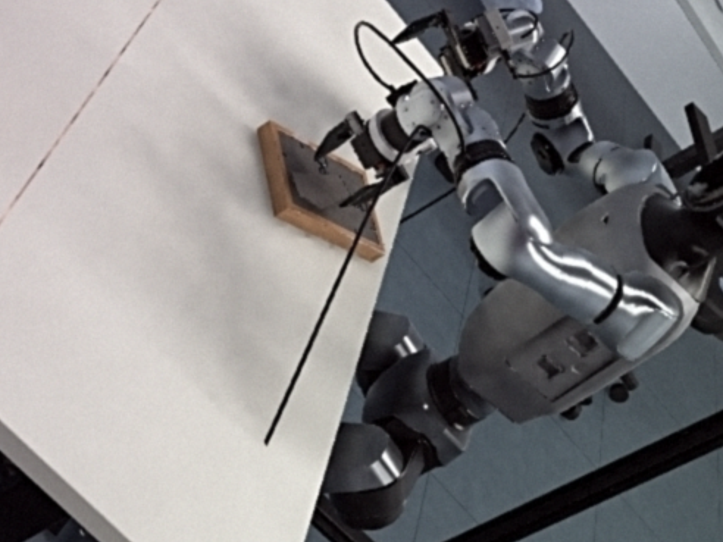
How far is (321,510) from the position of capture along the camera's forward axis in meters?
2.581

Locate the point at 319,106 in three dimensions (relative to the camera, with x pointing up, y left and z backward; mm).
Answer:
(204, 52, -1816)

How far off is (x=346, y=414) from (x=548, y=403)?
54.90 inches

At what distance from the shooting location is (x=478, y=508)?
330.2 centimetres

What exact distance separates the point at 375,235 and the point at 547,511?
95.9 cm

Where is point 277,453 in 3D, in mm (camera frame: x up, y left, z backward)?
(-174, 81, -1399)

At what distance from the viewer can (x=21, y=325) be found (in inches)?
47.42

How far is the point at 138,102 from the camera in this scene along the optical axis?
1502 mm

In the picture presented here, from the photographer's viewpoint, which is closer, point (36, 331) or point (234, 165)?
point (36, 331)

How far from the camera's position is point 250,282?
1.504 meters

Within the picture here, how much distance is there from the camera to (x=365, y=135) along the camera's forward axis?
1.576m

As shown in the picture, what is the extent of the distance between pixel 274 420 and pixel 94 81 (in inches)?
15.12

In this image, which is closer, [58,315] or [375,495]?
[58,315]

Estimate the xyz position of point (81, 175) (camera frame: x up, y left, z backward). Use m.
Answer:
(0.089, 0.261, -1.366)

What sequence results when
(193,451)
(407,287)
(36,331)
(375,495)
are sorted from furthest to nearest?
(407,287)
(375,495)
(193,451)
(36,331)

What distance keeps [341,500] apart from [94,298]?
1.792ft

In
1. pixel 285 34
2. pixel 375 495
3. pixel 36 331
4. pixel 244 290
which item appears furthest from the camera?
pixel 285 34

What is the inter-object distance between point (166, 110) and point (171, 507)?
473 millimetres

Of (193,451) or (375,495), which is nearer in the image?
(193,451)

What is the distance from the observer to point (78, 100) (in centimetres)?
142.0

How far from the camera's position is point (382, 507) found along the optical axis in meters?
1.733

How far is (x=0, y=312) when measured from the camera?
3.914 feet

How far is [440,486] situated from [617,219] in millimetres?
1663
